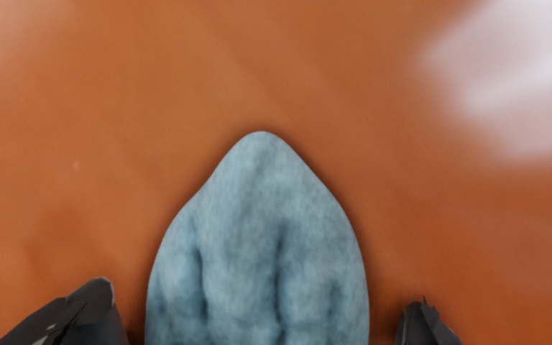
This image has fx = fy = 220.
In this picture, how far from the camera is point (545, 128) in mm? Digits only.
94
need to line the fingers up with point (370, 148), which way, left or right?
right
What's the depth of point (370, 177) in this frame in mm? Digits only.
94
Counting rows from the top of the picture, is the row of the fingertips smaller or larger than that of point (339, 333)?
smaller
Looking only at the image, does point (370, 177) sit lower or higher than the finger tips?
higher
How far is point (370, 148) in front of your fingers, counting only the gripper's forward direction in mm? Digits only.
21
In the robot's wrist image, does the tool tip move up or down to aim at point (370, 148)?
up
